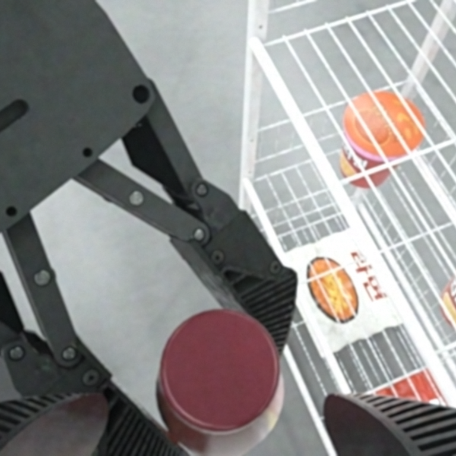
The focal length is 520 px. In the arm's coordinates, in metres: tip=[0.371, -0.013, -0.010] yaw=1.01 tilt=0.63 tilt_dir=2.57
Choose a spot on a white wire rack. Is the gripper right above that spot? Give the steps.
White wire rack: at (260, 62)
Spot straight below the gripper: (217, 391)
Gap right in the image ~ 0.032 m
Gap up in the image ~ 0.333 m
Image right, in the arm's axes = (cos(yaw), sin(yaw)) = (cos(1.01), sin(1.01)) = (0.532, 0.847)
Image up, in the arm's axes = (-sin(yaw), cos(yaw)) = (-0.847, 0.532)
Move = gap right * image right + gap up * image up = 0.032 * (0.532, 0.847) + 0.333 * (-0.847, 0.532) = (-0.265, 0.204) m
Goal = tip + move = (0.371, -0.013) + (-0.265, 0.204) = (0.106, 0.191) m
Length of the move = sqrt((-0.265)**2 + 0.204**2) = 0.334 m
Lined up (within 0.02 m)? 0.334 >= 0.02, so no
